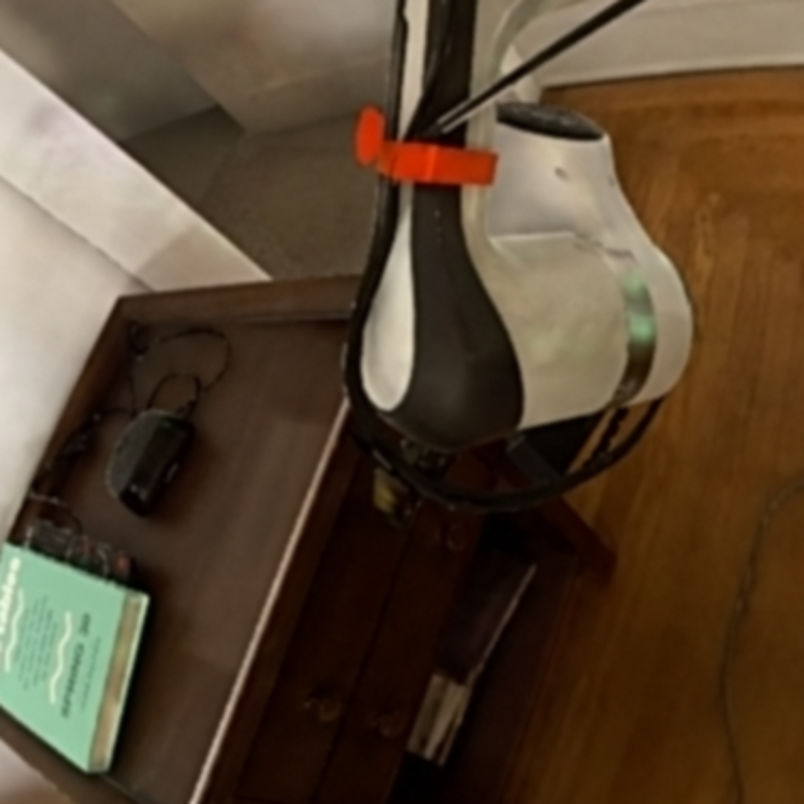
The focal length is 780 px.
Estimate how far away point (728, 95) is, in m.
1.333
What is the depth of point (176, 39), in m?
1.986
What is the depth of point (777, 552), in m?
0.972
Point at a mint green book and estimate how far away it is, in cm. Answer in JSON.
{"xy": [56, 672], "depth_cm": 65.8}
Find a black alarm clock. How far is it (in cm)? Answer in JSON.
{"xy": [152, 452], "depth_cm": 71.1}
